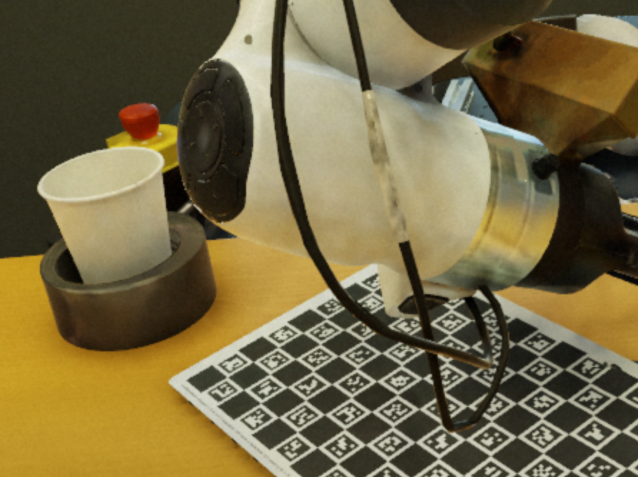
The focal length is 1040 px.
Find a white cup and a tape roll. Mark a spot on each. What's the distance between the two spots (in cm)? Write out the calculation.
White cup: pixel (115, 212), depth ≈ 70.8 cm
Tape roll: pixel (146, 319), depth ≈ 71.9 cm
Gap across the image ≈ 7.6 cm
Depth gap = 71.9 − 70.8 = 1.1 cm
Total distance = √(gap across the image² + depth gap²) = √(7.6² + 1.1²) = 7.7 cm
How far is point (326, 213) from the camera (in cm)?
45.2
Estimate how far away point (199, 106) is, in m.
0.457
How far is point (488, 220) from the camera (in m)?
0.497
